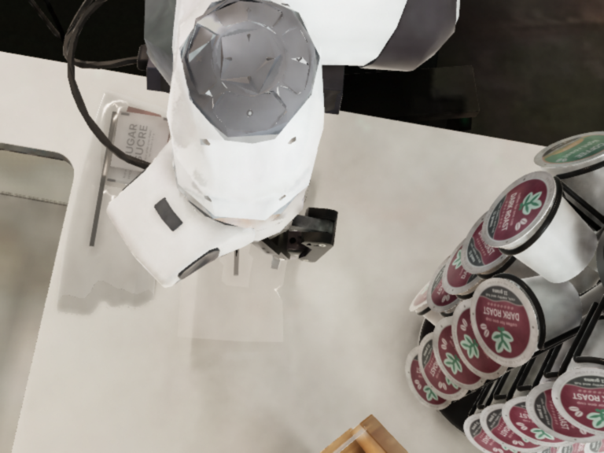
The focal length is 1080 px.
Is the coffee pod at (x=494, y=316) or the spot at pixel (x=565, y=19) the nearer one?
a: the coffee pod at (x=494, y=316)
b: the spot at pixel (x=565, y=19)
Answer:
a
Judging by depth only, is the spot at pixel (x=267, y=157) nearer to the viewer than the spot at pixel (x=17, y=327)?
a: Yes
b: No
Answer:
a
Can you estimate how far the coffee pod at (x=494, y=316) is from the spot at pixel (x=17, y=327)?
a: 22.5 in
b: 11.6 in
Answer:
a
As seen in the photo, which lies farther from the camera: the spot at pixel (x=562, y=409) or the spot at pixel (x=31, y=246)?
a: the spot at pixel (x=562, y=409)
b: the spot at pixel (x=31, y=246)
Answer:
b
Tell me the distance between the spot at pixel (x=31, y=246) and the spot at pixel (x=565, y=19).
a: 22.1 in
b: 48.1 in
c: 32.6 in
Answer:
b
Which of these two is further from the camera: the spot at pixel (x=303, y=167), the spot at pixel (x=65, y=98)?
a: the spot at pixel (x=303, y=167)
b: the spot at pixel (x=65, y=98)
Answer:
b
